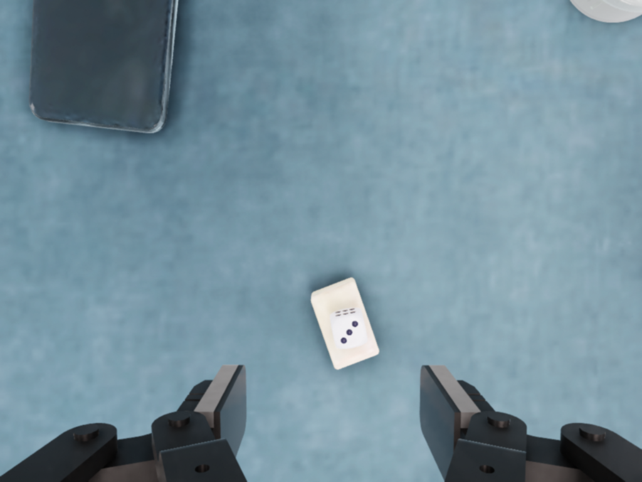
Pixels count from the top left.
The range from the camera to the spot at (226, 295) is 27.2 centimeters.
The range from the camera to the white die at (353, 326) is 24.0 centimeters.
The depth of the spot at (412, 332) is 27.2 centimeters.
Along the camera's viewing axis, the spot at (99, 238) is 27.0 centimeters out.
